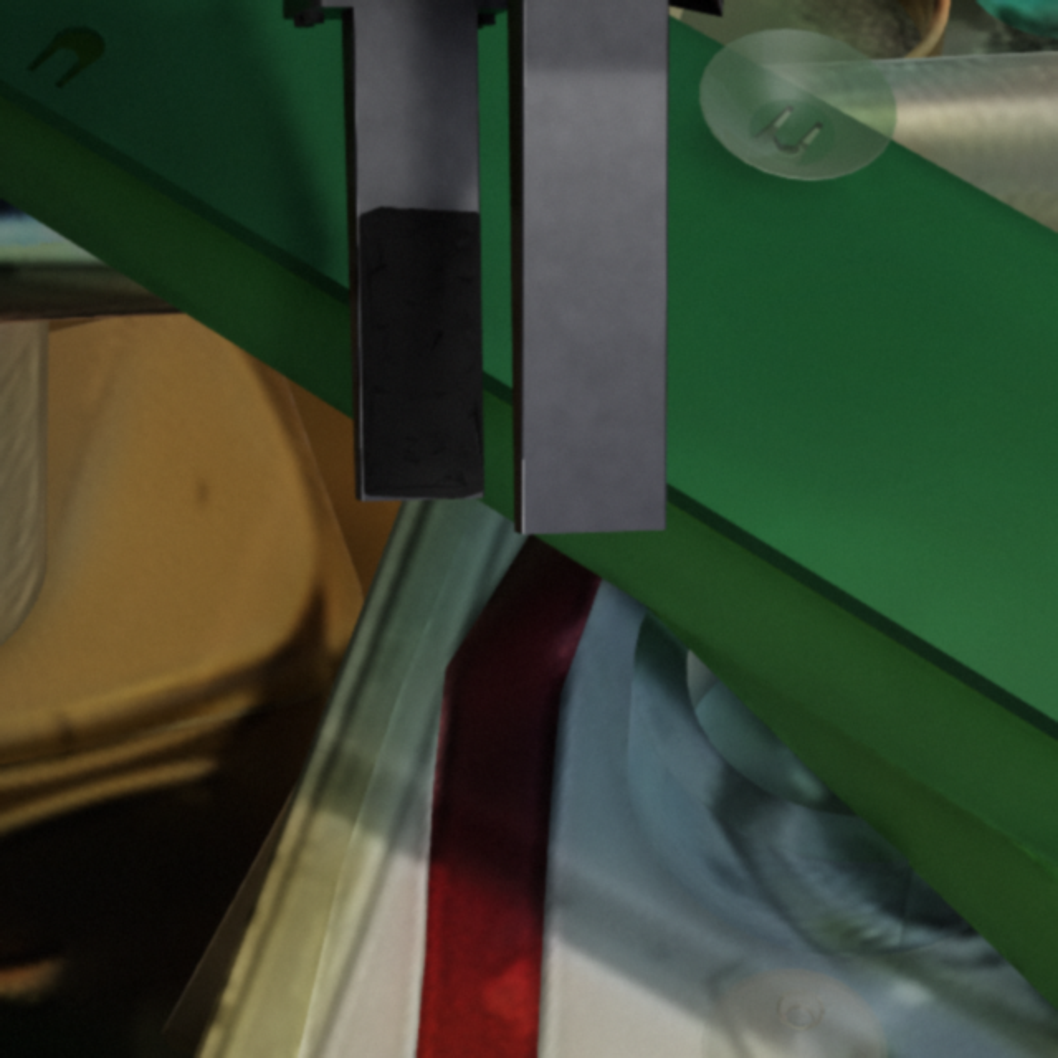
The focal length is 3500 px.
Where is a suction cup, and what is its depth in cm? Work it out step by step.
Location: (784, 91)
Endpoints: (702, 76), (893, 131)
Apparent size = sqrt((893 - 702)**2 + (131 - 76)**2) = 199 px
Real size ~ 4.3 cm
Depth = focal length * real size / apparent size = 3500 * 4.3 / 199 = 75.6 cm
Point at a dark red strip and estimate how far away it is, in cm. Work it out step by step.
Location: (471, 944)
Endpoints: (433, 790), (550, 806)
Apparent size = sqrt((550 - 433)**2 + (806 - 790)**2) = 118 px
Real size ~ 2.7 cm
Depth = focal length * real size / apparent size = 3500 * 2.7 / 118 = 80.1 cm
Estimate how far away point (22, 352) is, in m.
1.377
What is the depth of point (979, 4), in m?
0.973
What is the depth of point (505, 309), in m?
0.726
